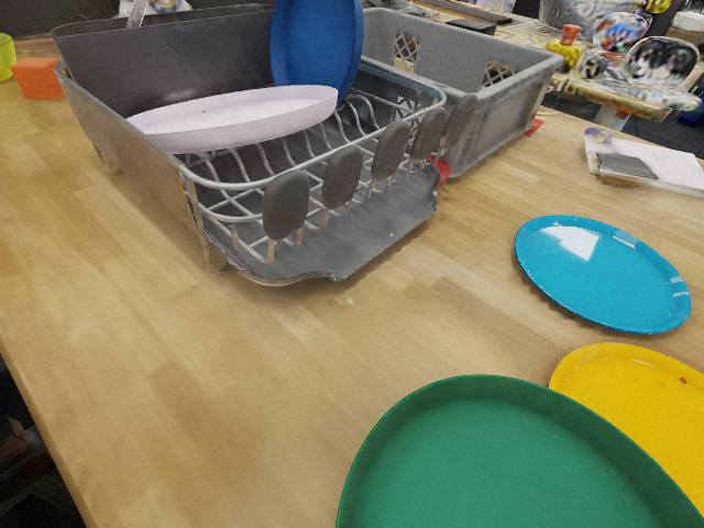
Euclidean the pale lavender plate near x=217, y=131–the dish rack near x=273, y=221:
12.3 centimetres
distance from camera to the spot at x=595, y=318:
35.4 centimetres
viewer distance to the dish rack near x=273, y=221:
25.9 centimetres
the pale lavender plate near x=217, y=131 depth value:
32.0 centimetres
camera range to the bright blue plate near x=571, y=273:
39.7 centimetres
depth of the spot at x=618, y=310:
36.4 centimetres
